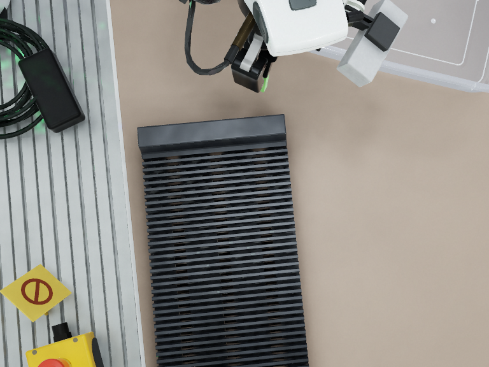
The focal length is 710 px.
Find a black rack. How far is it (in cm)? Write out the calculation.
Location: (196, 154)
Edge pixels: (150, 253), (295, 240)
Apparent size = sqrt((295 - 150)**2 + (253 - 240)**2) = 146 px
Real size ~ 17.7 cm
Distance from the camera = focal length * real size / apparent size = 710 * 17.7 / 146 = 86.1 cm
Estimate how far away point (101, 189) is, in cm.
100.8
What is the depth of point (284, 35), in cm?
53.8
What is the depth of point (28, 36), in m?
1.014
